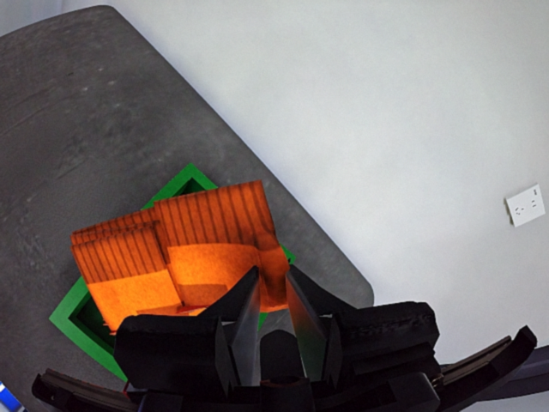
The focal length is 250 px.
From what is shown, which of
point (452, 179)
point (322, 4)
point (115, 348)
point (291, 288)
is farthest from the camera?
point (452, 179)

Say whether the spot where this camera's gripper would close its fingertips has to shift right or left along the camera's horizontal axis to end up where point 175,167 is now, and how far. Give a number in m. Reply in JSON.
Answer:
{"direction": "left", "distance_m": 0.210}

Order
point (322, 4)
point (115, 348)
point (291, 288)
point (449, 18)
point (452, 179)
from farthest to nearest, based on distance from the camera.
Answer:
point (452, 179), point (322, 4), point (449, 18), point (291, 288), point (115, 348)

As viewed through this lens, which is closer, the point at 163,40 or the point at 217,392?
the point at 217,392

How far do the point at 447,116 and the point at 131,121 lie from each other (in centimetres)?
64.6

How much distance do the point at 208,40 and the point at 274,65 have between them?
0.19m

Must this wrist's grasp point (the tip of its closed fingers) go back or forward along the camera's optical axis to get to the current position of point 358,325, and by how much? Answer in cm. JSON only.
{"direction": "back", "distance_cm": 8.3}

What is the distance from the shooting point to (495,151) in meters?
0.34

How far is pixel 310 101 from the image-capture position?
0.49 m

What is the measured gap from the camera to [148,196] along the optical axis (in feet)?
1.45

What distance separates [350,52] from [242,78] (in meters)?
0.26

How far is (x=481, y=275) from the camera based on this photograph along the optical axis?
0.49 m

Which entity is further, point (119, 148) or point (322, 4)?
point (119, 148)

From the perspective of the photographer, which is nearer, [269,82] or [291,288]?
[291,288]

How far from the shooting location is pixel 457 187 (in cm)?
42.4

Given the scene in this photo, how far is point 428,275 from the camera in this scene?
0.59m

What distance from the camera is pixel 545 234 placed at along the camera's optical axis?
0.33m

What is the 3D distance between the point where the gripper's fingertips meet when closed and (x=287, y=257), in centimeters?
36.3

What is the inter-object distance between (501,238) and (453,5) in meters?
0.50

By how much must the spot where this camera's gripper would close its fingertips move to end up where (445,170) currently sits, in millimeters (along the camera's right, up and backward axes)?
(348, 109, -289)

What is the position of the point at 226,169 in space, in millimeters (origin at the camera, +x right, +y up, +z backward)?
(-114, 85, -573)

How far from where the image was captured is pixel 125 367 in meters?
0.04

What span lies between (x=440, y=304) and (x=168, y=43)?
3.707ft

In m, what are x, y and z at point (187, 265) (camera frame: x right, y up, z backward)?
(-0.058, -0.040, -0.157)

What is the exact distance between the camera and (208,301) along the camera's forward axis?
161mm

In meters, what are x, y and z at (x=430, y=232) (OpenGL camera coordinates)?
(0.375, -0.063, -0.519)

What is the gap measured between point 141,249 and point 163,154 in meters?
0.40
